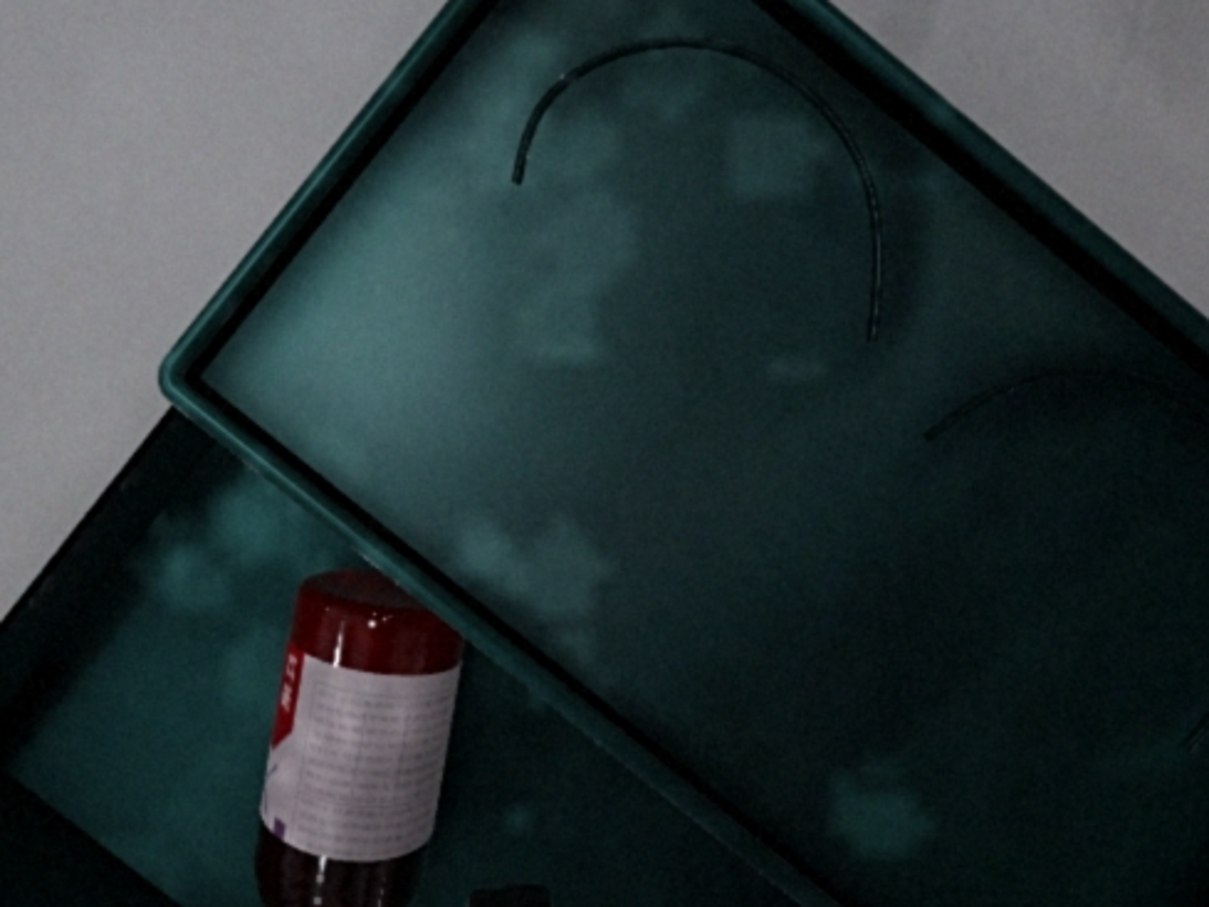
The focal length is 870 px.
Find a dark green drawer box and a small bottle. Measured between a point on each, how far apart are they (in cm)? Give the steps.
Dark green drawer box: pixel (797, 349), depth: about 17.5 cm
Small bottle: pixel (364, 675), depth: about 19.8 cm
Offset across the image: about 11.6 cm
Depth offset = 19.8 - 17.5 = 2.3 cm
Total distance = sqrt(offset across the image^2 + depth offset^2) = sqrt(11.6^2 + 2.3^2) = 11.8 cm
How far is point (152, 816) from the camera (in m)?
0.24
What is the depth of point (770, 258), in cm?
17.4
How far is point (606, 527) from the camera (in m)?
0.18
